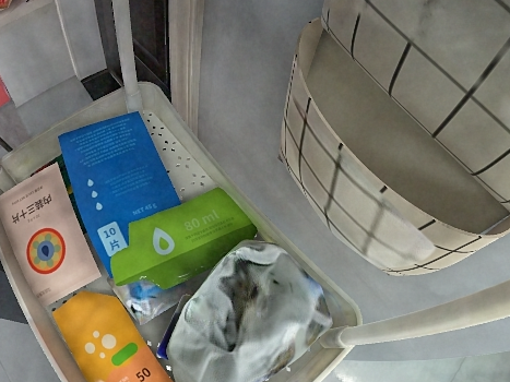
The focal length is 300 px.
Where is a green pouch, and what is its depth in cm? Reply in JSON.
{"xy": [204, 227], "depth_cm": 27.3}
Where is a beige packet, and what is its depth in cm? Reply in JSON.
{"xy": [56, 242], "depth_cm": 24.1}
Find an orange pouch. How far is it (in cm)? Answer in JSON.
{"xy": [118, 375], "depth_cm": 20.9}
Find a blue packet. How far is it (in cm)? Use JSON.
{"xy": [115, 198], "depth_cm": 26.6}
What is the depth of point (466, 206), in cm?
16.6
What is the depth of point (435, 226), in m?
0.126
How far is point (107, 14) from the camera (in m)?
0.849
